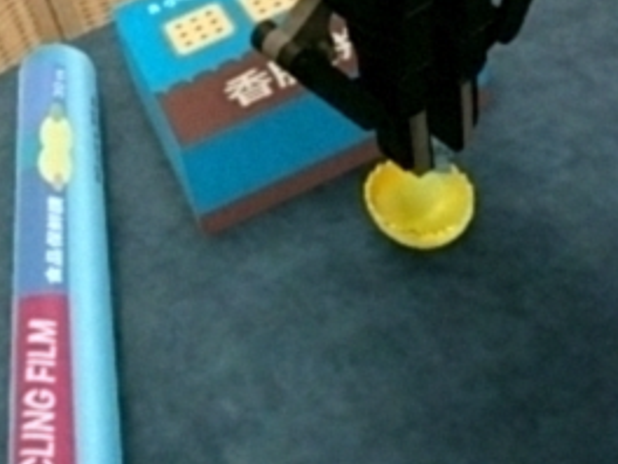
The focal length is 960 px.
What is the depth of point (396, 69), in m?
0.35
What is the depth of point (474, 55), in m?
0.37
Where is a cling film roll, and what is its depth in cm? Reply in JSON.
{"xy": [50, 401], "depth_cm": 37.1}
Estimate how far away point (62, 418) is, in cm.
36.5
